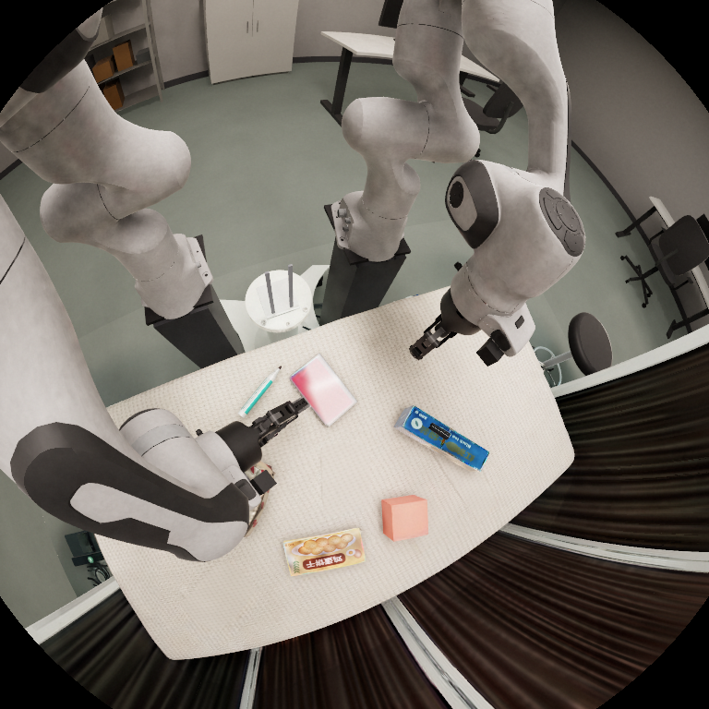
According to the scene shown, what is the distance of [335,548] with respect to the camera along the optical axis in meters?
0.477

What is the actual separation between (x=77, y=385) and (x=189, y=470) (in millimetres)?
158

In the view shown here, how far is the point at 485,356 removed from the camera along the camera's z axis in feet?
1.184

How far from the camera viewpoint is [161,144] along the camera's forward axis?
0.252 meters

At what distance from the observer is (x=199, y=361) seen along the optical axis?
847mm

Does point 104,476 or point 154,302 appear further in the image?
point 154,302

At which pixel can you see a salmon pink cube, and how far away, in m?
[413,524], 0.475 m

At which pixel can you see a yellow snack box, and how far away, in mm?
(305,550), 467 mm

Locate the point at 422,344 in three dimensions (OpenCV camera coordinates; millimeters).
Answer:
(99, -14, 422)

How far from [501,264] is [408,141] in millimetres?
284

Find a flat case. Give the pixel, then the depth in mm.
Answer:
(328, 385), 579 mm

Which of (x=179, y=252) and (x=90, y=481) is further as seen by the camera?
(x=179, y=252)

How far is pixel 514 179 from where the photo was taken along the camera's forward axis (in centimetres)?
23.5

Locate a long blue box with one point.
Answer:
(410, 422)

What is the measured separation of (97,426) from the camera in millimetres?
110

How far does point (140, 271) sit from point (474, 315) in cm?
53.4

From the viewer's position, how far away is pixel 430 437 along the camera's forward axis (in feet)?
1.802

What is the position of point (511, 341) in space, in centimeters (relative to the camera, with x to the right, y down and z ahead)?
(19.2, -1.6, 32.6)

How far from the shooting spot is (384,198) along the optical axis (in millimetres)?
522

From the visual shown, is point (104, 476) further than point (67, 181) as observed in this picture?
No

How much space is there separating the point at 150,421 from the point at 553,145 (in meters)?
0.561
